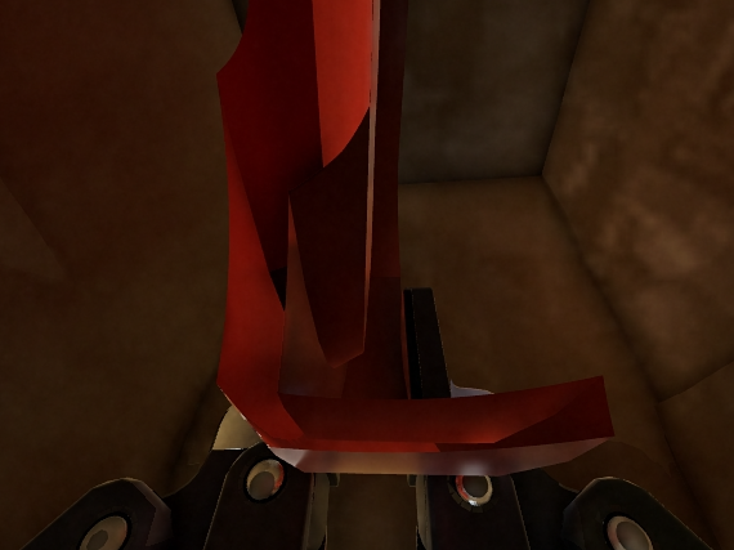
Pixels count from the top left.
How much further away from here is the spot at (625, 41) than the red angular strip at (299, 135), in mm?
124 mm.
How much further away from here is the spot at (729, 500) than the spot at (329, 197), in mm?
72 mm.
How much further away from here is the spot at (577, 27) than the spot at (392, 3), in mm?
44 mm.
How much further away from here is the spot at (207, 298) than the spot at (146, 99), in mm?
38 mm.
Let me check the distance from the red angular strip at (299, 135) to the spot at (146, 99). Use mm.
Estimated: 118 mm.
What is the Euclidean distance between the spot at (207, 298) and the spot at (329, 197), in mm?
Looks like 141 mm.
